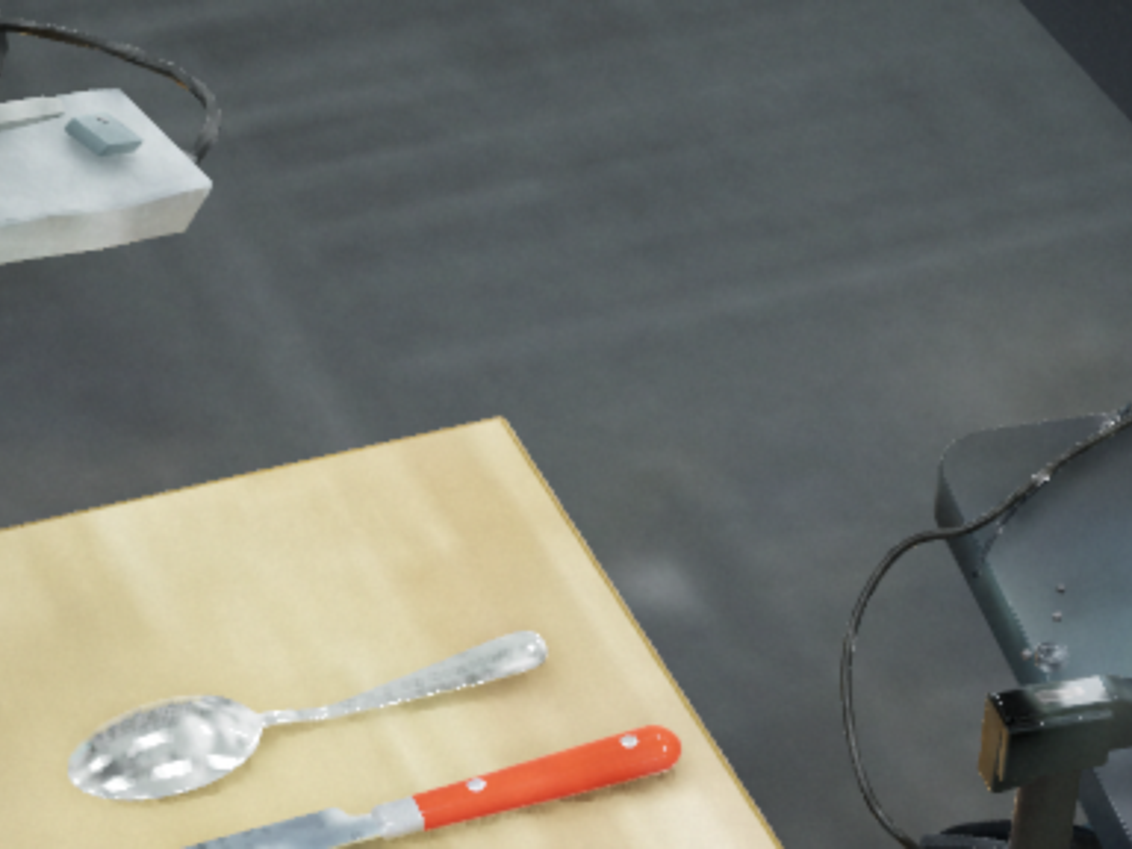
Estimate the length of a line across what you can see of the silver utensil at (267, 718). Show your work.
Physical span ~ 15.6 cm
Edges: (68, 775), (542, 640)
Span in pixels = sqrt((542 - 68)**2 + (775 - 640)**2) = 493 px
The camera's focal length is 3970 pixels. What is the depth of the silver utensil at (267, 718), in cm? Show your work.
Depth = focal length * physical span / span in pixels = 3970 * 15.6 / 493 = 125.6 cm
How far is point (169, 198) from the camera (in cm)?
108.2
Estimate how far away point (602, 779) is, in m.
1.213
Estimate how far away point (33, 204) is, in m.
1.030
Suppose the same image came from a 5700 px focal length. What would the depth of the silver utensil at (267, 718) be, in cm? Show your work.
Depth = focal length * physical span / span in pixels = 5700 * 15.6 / 493 = 180.4 cm
